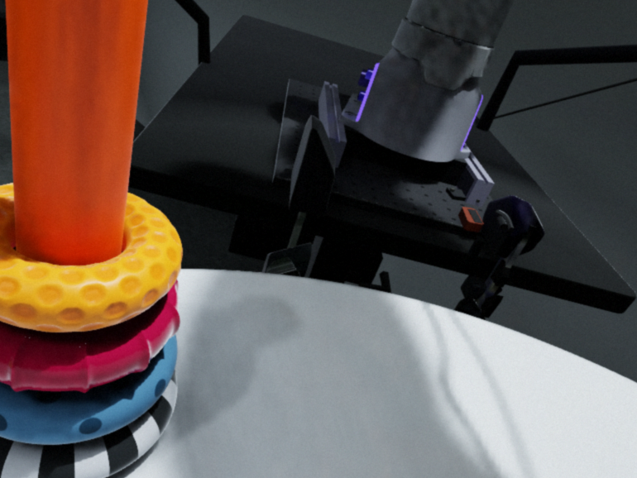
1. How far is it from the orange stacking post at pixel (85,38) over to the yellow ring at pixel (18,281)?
0.079 metres.
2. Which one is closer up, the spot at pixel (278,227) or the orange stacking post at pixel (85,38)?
The orange stacking post at pixel (85,38).
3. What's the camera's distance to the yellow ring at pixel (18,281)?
0.156 metres.
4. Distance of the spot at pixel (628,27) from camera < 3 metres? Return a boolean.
True
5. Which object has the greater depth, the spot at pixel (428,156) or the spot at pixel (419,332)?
The spot at pixel (428,156).
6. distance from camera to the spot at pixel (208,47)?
0.923 metres.
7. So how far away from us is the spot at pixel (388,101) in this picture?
0.646 metres.
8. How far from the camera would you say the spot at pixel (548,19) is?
1.535 metres.
